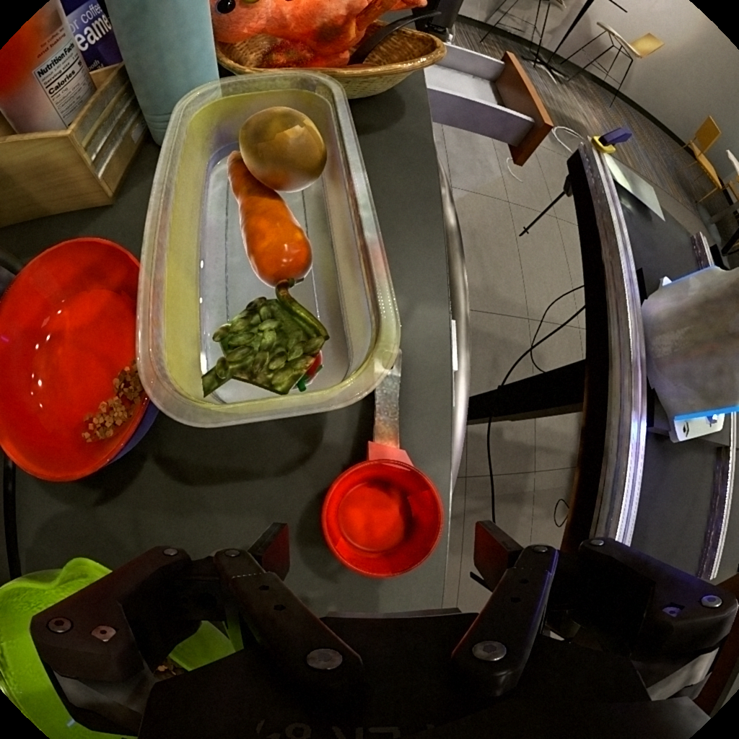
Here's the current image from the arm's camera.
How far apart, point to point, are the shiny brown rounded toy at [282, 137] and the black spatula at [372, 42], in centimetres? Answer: 21.5 cm
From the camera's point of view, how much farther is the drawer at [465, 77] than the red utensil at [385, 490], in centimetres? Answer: 30.0 cm
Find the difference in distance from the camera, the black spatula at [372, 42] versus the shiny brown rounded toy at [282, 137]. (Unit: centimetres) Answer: 6.7 cm
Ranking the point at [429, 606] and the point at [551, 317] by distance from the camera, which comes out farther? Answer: The point at [551, 317]
